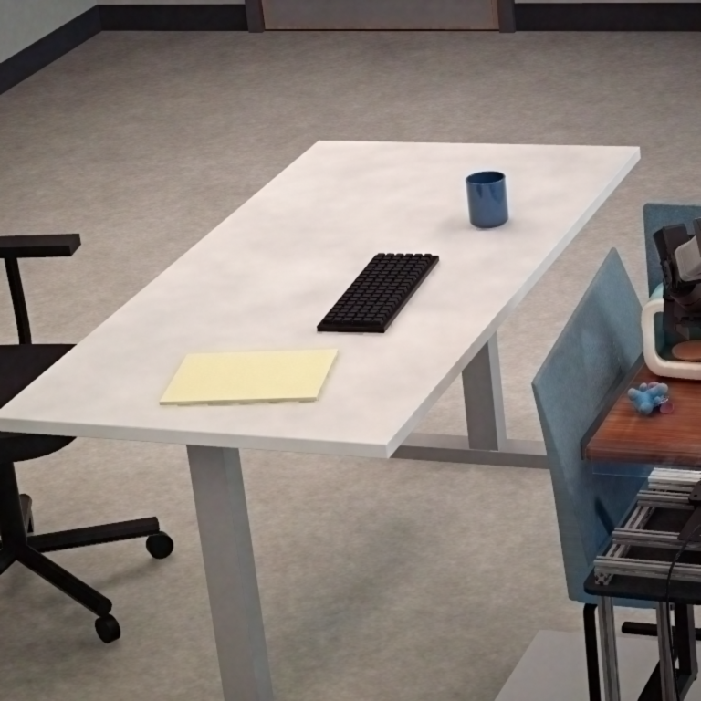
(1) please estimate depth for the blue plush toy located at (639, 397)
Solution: Roughly 4.27 m.
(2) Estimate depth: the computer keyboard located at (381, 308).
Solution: 4.64 m or so.
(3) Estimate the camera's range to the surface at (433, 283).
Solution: Looks like 4.78 m.
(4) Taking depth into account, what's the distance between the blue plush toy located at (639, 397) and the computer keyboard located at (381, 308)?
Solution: Straight line: 0.60 m.
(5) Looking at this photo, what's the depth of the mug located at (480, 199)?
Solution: 5.00 m or so.
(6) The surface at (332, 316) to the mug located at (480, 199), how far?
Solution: My estimate is 0.53 m.
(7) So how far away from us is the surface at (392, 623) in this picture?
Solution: Looks like 5.06 m.
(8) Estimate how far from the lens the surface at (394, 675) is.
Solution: The camera is 4.87 m from the surface at (394, 675).
